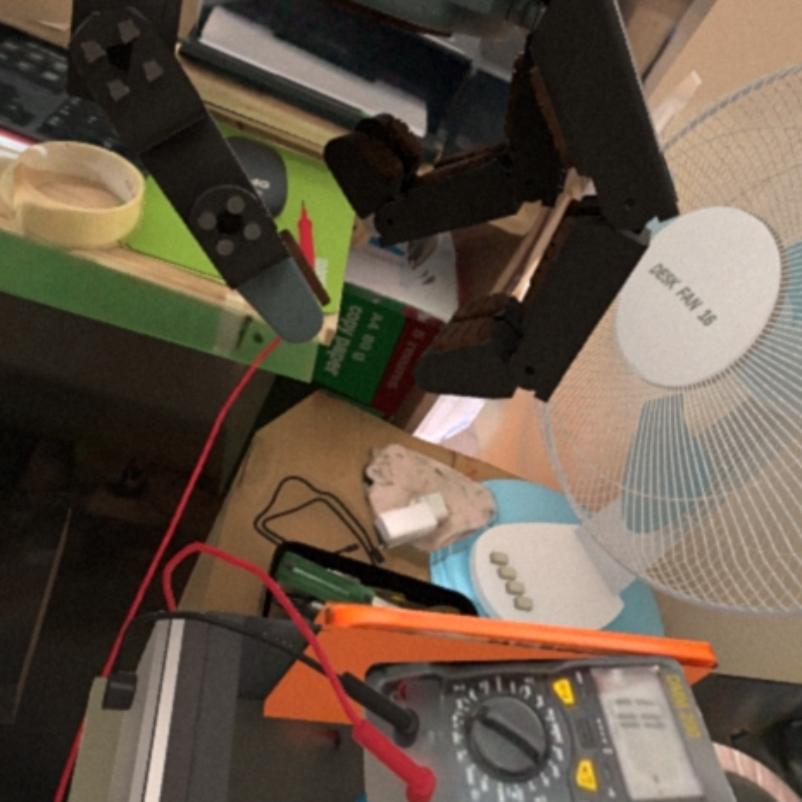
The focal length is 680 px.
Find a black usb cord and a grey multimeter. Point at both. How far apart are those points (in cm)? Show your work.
Black usb cord: pixel (376, 554), depth ~ 65.9 cm
Grey multimeter: pixel (602, 745), depth ~ 26.4 cm
Gap in the image plane ~ 10.7 cm
Depth gap = 65.9 - 26.4 = 39.5 cm
Distance = sqrt(gap in the image plane**2 + depth gap**2) = sqrt(10.7**2 + 39.5**2) = 40.9 cm
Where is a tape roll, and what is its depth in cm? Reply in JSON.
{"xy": [69, 225], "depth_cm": 41.7}
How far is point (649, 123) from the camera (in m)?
0.140
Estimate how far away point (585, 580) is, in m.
0.698
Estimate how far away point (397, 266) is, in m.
0.761
